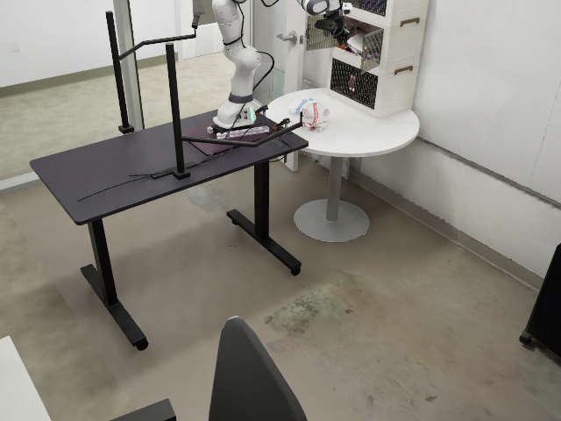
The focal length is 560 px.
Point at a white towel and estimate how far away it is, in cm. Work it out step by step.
Position in the image: (314, 112)
Opposite edges: (314, 132), (316, 102)
Apparent span = √((316 - 314)² + (132 - 102)²) = 30 px
Physical span ≈ 16.6 cm
Distance from the camera = focal length · physical span / apparent span = 560 · 16.6 / 30 = 309.9 cm
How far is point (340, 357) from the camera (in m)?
2.74
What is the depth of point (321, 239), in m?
3.52
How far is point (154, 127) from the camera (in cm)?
293.5
